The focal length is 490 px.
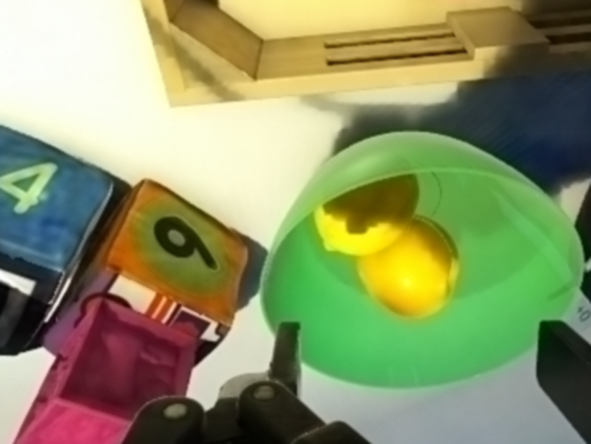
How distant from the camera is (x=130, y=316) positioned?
24.7 cm

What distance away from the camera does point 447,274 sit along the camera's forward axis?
10.46 inches

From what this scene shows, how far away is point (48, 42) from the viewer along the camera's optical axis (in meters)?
0.243

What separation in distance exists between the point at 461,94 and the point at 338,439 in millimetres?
215

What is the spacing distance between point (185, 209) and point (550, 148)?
0.219 metres

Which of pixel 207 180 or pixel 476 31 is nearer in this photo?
pixel 476 31

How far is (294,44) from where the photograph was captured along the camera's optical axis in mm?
229

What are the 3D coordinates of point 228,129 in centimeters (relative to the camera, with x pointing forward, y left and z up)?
(27.4, 3.7, 5.3)

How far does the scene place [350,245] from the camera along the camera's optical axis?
0.839 ft

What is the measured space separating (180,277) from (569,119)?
0.230 meters

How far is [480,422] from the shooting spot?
1.546 ft

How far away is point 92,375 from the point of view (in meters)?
0.219

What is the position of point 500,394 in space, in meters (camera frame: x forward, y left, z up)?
(0.442, -0.182, -0.150)

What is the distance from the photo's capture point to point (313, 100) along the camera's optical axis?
0.858ft

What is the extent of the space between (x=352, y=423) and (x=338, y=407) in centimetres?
3.1
